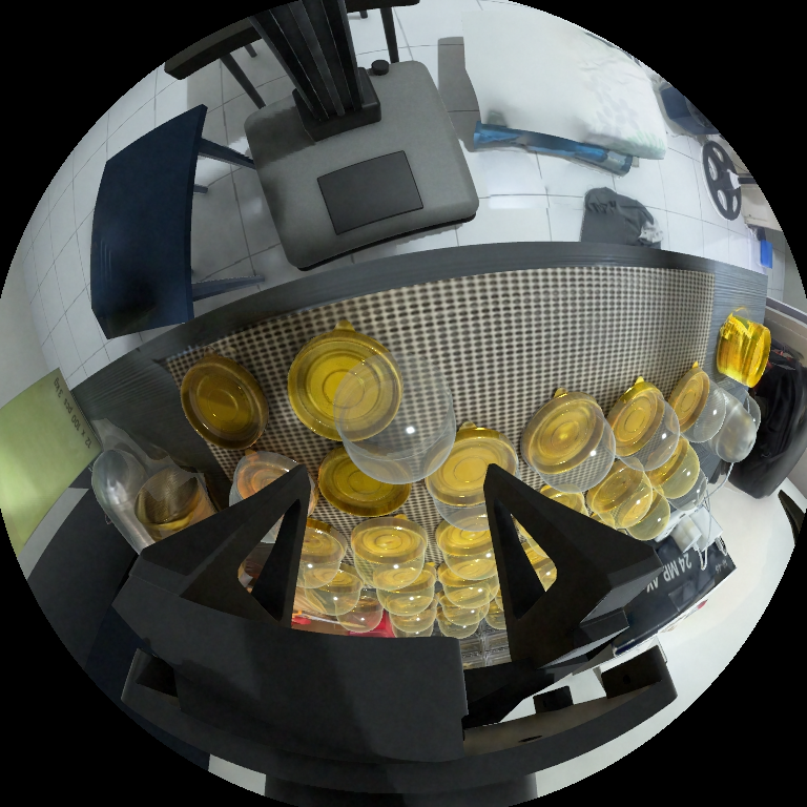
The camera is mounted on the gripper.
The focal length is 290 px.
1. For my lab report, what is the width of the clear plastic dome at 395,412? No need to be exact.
6 cm.
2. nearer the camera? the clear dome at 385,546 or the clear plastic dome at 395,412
The clear plastic dome.
